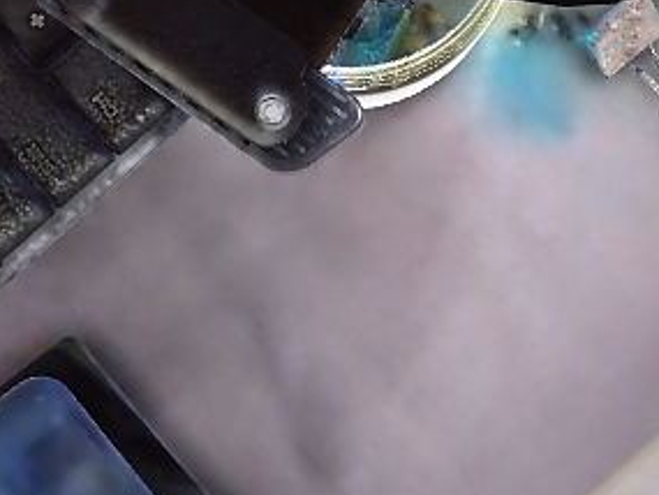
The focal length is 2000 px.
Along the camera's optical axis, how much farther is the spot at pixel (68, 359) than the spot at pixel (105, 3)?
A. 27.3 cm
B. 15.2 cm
B
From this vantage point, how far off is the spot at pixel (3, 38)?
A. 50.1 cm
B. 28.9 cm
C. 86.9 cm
A
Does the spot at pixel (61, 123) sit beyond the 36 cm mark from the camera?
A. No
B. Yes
B
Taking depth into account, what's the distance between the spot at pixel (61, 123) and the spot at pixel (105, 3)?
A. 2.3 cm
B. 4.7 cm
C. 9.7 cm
C
